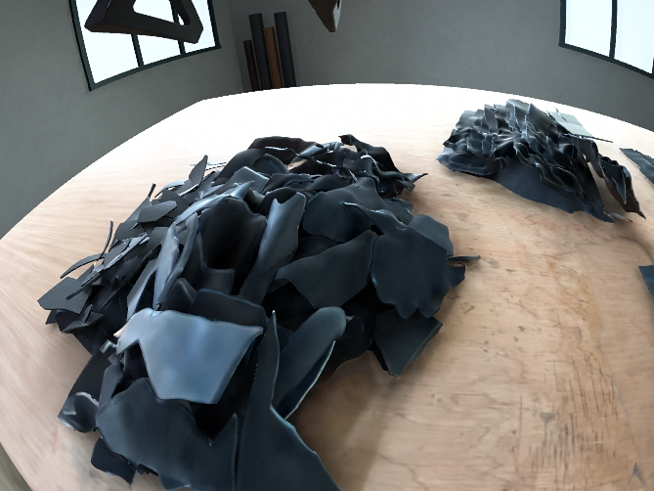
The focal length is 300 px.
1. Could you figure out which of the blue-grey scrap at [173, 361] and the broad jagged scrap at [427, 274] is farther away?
The broad jagged scrap is further.
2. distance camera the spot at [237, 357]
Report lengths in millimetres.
Approximately 106 mm.
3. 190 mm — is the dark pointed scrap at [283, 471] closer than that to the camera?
yep
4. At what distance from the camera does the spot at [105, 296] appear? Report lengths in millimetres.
About 174 mm.
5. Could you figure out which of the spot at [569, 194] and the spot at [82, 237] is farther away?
The more distant is the spot at [82, 237].
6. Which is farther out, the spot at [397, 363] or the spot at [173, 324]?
The more distant is the spot at [397, 363].
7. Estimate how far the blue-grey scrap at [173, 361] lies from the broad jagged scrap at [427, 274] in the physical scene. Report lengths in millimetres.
Estimated: 145 mm.
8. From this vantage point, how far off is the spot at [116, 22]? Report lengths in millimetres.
Around 94 mm.
